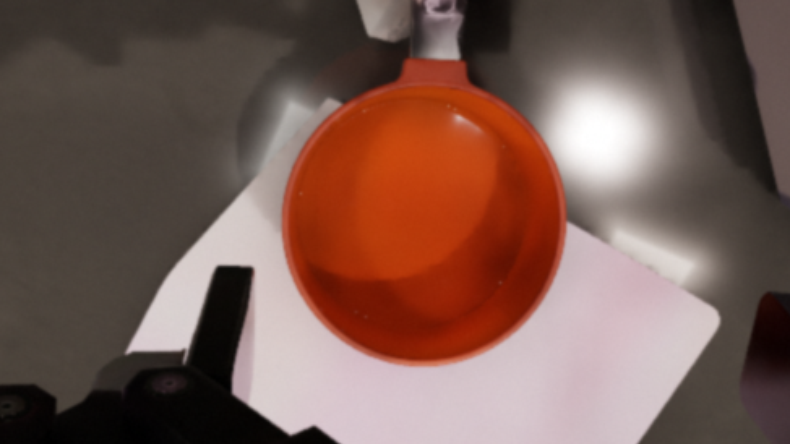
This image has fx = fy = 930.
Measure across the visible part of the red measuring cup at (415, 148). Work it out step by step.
Real size ≈ 6.3 cm
Opposite edges: (284, 193), (520, 113)
Apparent size = √((520 - 284)² + (193 - 113)²) = 249 px
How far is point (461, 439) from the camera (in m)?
0.30
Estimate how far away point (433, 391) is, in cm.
29.5
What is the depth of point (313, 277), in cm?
26.4
